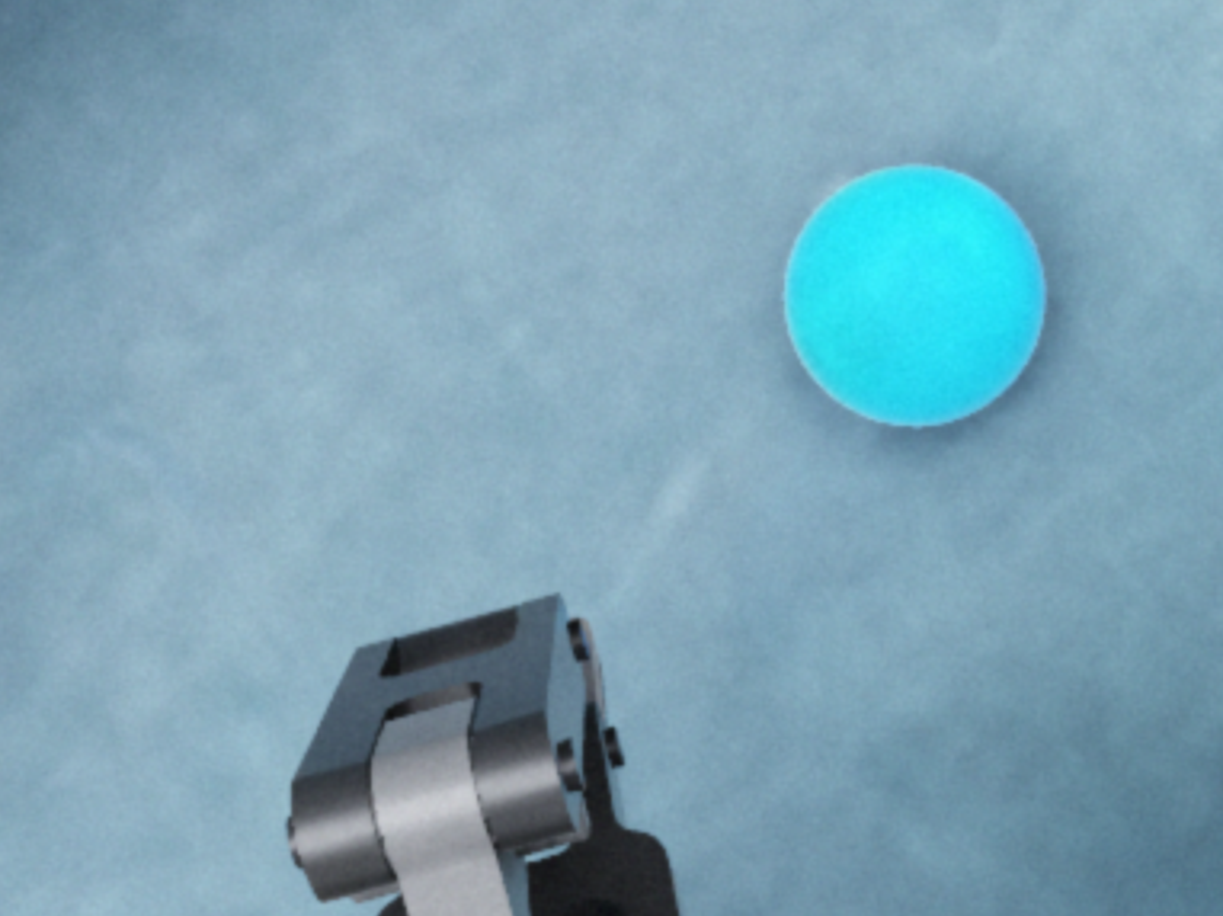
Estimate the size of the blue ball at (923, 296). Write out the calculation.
Real size: about 4.9 cm
Endpoints: (784, 296), (1043, 296)
Size in the image = 1043 - 784 = 259 px
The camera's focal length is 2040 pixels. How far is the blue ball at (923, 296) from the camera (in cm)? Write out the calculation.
Distance = focal length * real size / size in the image = 2040 * 4.9 / 259 = 38.6 cm
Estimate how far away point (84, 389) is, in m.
0.42
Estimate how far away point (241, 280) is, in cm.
42.1
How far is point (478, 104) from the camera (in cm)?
42.7
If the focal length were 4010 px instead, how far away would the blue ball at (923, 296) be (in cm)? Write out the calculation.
Distance = focal length * real size / size in the image = 4010 * 4.9 / 259 = 75.9 cm
